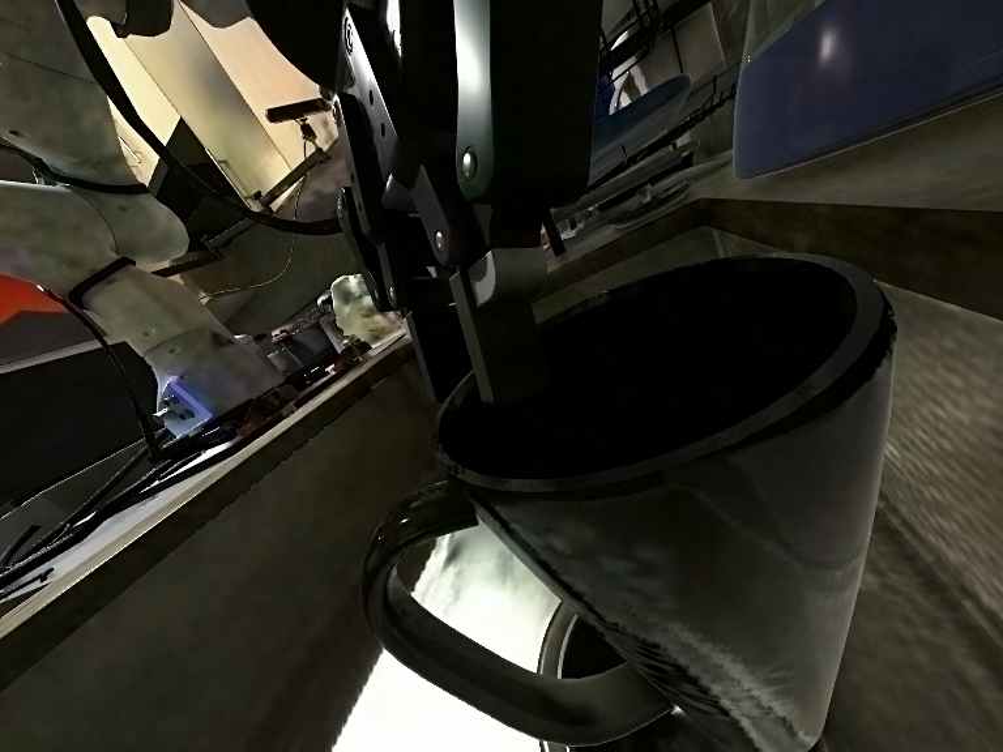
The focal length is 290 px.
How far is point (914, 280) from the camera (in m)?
0.075
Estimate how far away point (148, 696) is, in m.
0.180
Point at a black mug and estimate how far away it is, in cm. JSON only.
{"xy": [724, 475], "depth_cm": 3.0}
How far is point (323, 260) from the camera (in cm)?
154.1
